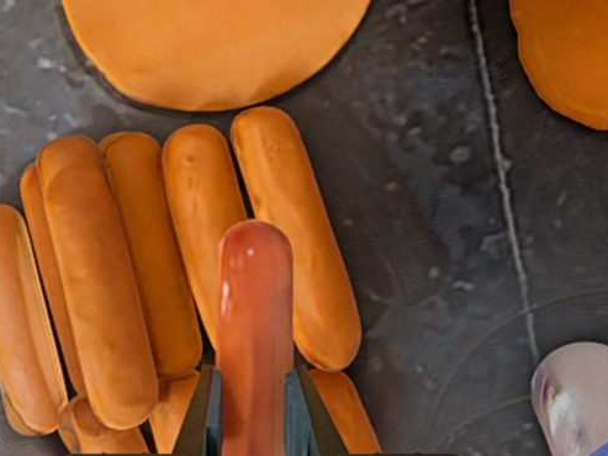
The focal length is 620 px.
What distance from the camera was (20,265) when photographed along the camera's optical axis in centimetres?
29.0

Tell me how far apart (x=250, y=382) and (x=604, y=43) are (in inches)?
7.84

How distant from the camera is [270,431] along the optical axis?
7.63 inches

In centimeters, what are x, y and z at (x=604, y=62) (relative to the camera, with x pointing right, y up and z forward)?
(12.2, 6.9, 26.6)

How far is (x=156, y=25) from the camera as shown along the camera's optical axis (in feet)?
0.895

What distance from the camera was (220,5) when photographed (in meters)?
0.271

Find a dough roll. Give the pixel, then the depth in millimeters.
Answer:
(323, 271), 273 millimeters

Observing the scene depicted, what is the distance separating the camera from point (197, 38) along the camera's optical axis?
274 millimetres

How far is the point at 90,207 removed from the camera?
25.2 centimetres

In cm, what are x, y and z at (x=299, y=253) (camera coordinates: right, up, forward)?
(-0.3, -1.1, 26.8)

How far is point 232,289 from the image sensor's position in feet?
0.611

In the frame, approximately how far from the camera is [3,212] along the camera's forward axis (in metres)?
0.286

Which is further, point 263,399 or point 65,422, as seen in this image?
point 65,422

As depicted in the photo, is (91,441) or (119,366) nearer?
(119,366)

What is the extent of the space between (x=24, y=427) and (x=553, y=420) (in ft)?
0.790

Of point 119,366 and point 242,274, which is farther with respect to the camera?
point 119,366

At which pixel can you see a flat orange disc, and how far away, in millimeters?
[169, 0], 271 millimeters

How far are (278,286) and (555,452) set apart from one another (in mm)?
143

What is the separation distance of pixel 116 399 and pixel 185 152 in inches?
4.36
